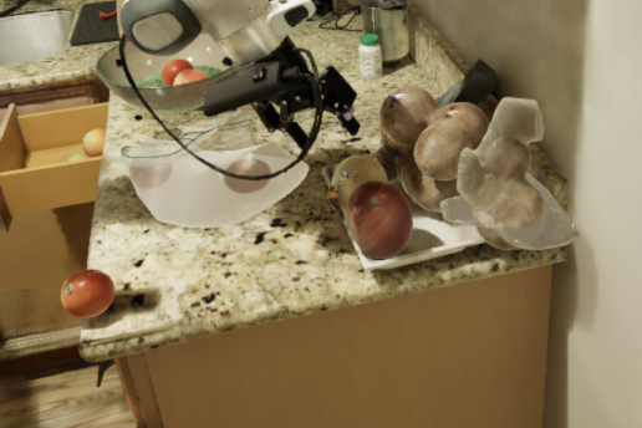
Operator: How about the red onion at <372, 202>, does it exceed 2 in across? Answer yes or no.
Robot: yes
